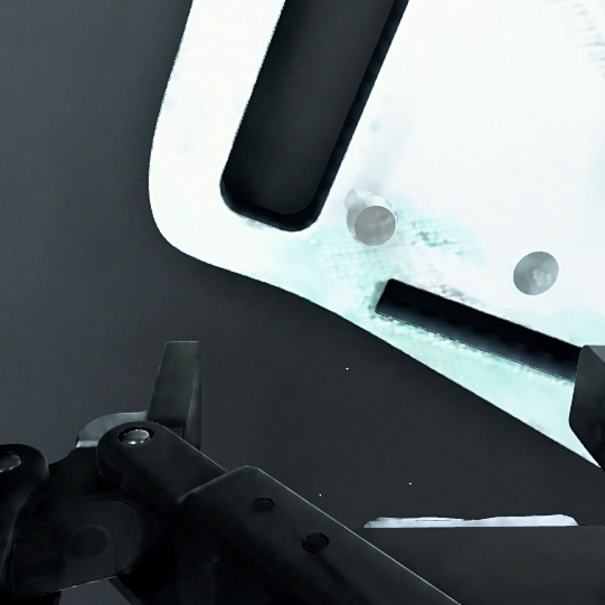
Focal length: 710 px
(1) Tell me the distance between the camera and point (482,461).
Solution: about 246mm
(2) Camera distance of point (114,276)?
Solution: about 211mm
(3) From the viewpoint of this shot, is point (280,93) under 400mm away? Reply YES or NO.
Solution: YES
(4) which is deeper point (578,254) or point (513,586)
Solution: point (578,254)
(5) point (597,484) or point (358,40) nearer to camera
Solution: point (358,40)
(6) How far does point (513,586) sit from point (578,254)?
Solution: about 132mm
